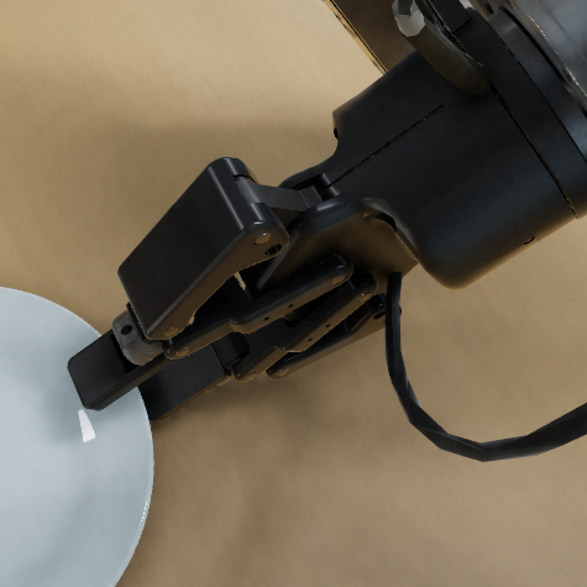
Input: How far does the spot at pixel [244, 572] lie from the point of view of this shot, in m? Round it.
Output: 0.37
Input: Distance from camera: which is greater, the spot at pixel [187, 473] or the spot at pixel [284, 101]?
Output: spot at pixel [284, 101]
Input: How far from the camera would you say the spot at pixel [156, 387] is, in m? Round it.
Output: 0.38
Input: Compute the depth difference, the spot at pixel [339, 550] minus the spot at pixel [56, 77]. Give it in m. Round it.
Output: -0.10
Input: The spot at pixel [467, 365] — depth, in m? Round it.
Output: 0.43
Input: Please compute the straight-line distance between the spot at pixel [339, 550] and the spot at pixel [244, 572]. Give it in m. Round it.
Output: 0.04
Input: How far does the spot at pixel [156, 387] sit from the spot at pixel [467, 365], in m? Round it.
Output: 0.14
